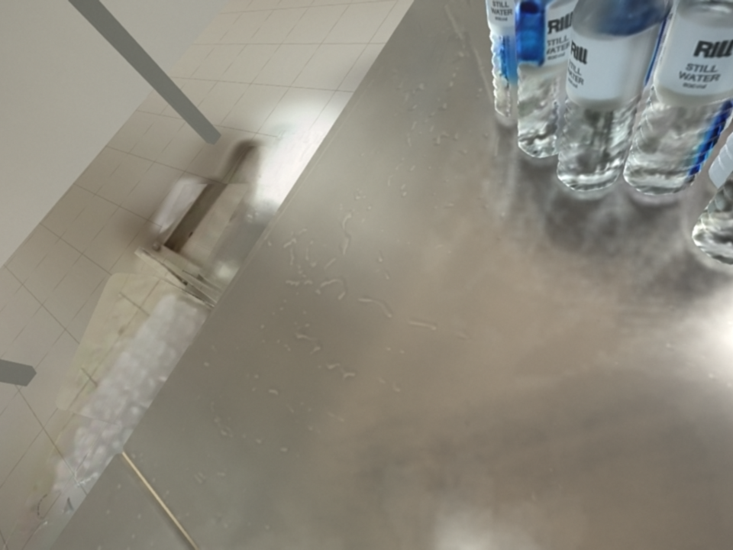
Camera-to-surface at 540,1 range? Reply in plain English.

The picture puts the surface at 540,1 at a depth of 307 mm.

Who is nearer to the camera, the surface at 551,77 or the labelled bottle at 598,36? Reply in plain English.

Of the surface at 551,77 and the labelled bottle at 598,36, the lower depth value goes to the labelled bottle at 598,36.

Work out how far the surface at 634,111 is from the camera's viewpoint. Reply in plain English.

The distance from the camera to the surface at 634,111 is 336 mm.

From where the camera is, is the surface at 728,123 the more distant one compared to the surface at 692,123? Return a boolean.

true

